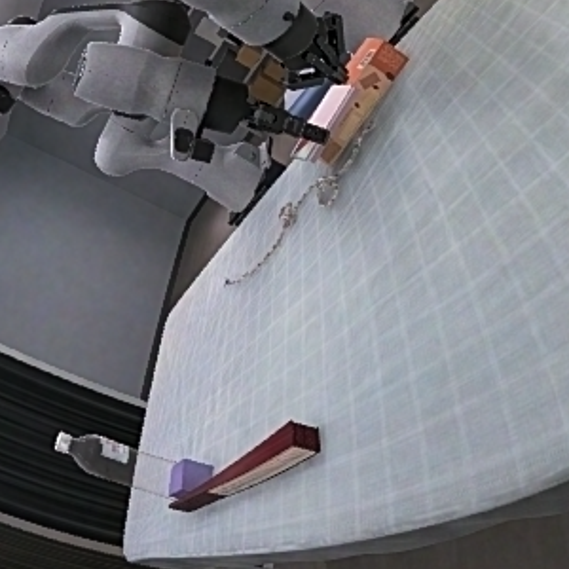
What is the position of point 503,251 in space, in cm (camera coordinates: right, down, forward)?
(17.9, -2.7, 31.2)

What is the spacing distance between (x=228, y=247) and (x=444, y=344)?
71.9cm

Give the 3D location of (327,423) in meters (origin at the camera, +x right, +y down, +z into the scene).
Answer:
(0.044, 0.144, 0.417)

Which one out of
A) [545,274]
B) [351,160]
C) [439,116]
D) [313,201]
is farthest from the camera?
[313,201]

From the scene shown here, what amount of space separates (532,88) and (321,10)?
481 millimetres

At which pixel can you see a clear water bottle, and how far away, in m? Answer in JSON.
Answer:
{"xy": [95, 454], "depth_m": 0.568}

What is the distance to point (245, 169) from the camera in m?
0.955

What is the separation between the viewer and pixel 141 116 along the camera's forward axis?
0.525 meters

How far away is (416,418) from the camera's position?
12.70 inches

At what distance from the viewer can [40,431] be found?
1200mm

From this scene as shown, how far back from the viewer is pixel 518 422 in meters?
0.242

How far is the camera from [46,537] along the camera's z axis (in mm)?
997

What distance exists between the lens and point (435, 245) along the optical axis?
15.27 inches

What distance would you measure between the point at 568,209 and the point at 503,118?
145mm

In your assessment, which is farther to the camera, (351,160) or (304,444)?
(351,160)

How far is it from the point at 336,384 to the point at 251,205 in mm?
638

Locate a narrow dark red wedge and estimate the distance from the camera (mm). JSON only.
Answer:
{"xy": [270, 463], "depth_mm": 423}

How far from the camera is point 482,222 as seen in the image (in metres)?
0.343
